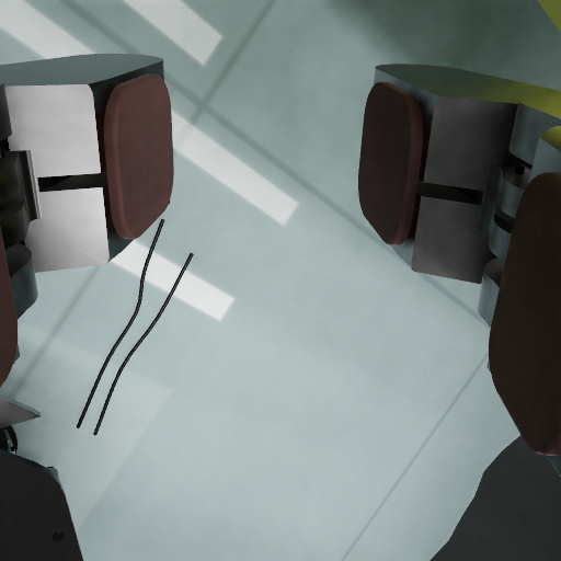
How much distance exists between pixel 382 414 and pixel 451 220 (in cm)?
115.1

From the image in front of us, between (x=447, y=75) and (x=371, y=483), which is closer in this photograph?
(x=447, y=75)

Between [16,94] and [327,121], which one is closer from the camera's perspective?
[16,94]

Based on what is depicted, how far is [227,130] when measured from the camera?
35.05 inches

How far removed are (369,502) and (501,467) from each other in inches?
13.10

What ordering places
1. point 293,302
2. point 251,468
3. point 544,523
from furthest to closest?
point 544,523, point 251,468, point 293,302

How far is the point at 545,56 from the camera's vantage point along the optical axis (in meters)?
1.08

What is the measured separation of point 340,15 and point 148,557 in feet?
3.21

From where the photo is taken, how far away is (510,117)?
0.10m

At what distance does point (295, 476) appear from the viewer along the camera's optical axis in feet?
3.84

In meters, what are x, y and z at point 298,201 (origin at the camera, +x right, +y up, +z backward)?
(0.029, 0.129, -0.976)

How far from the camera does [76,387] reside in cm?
92.7

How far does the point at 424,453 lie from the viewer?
4.263 ft

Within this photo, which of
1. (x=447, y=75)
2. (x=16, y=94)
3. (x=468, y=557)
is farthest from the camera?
(x=468, y=557)

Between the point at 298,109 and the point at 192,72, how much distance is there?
174 mm

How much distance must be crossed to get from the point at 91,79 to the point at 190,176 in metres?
0.80

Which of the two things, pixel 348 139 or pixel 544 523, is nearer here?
pixel 348 139

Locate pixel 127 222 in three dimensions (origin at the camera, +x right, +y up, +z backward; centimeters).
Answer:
(-2.9, 1.1, -11.4)

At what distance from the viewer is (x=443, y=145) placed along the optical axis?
0.343ft

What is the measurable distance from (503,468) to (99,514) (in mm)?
890

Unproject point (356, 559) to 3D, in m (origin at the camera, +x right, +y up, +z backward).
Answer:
(0.168, -0.615, -1.324)

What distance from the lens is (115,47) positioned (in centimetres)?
79.3

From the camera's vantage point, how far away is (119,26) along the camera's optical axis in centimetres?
78.7
